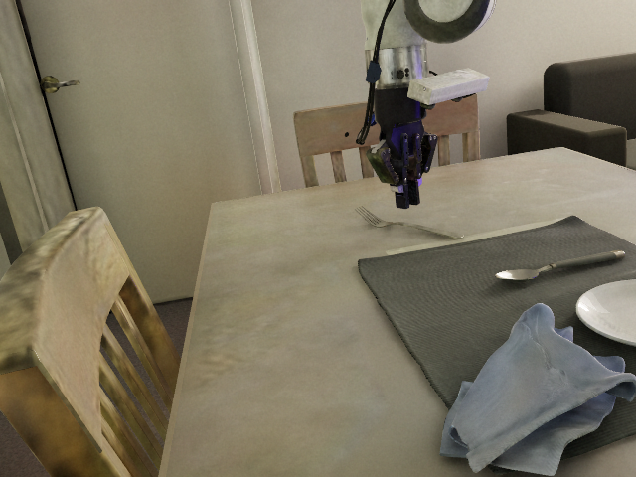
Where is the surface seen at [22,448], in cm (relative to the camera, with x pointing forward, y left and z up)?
(186.4, 88.2, -62.7)

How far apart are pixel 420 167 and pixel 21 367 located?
0.631m

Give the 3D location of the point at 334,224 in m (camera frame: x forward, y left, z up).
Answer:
(1.006, -0.027, 0.024)

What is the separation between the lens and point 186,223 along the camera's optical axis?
2670 mm

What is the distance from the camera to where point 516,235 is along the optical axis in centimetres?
83.2

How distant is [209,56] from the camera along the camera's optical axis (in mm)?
2479

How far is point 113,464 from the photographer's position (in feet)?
1.514

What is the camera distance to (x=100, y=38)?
240.9 cm

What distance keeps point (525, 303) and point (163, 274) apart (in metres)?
2.275

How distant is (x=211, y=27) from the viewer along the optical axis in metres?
2.448

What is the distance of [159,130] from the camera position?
8.334 ft

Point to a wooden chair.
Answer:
(81, 282)

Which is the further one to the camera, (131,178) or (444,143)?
(131,178)

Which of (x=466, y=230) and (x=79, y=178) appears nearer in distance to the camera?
(x=466, y=230)

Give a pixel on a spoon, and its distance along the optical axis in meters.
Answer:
[525,276], 0.696 meters

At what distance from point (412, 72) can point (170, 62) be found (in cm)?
186.0

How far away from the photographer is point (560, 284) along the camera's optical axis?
66.8 cm

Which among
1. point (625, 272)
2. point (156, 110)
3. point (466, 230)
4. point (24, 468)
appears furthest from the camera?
point (156, 110)

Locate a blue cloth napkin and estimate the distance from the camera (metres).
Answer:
(548, 403), 0.424 metres

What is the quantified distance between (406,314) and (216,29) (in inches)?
81.83

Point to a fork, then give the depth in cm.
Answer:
(379, 224), 96.7 cm
